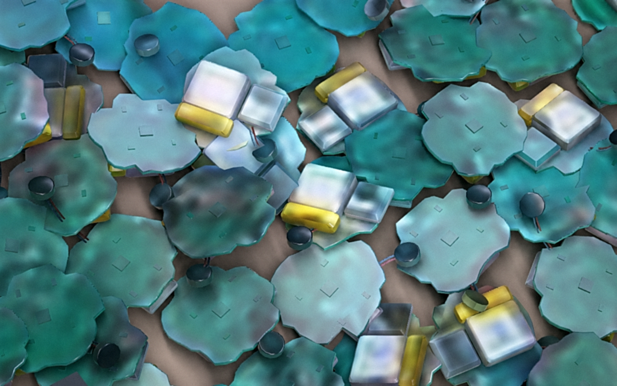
Q1. how far away is the teal scalloped disc located at <218, 327> from the camera in this shot
A: 98.6 inches B: 35.6 inches C: 21.4 inches D: 59.3 inches
A1. C

Q2. What's the distance from my viewpoint to the circuit board located at <445, 42>?
A: 22.7 inches B: 9.0 inches C: 14.3 inches D: 5.7 inches
A2. A

Q3. How far back from the lens is pixel <478, 81>?
A: 15.3 inches B: 22.6 inches C: 33.3 inches
A3. B

Q4. camera to pixel <368, 226> distance pls
A: 31.2 inches B: 21.8 inches
A4. B

Q5. Distance of pixel <184, 48> from the lens?
A: 10.9 inches B: 22.6 inches
A5. B

Q6. Is pixel <125, 348> nearer than 30 inches to the camera or not?
A: No B: Yes
A6. B

Q7. Tell me the distance from the camera to pixel <551, 383>.
A: 21.3 inches B: 12.6 inches
A7. A

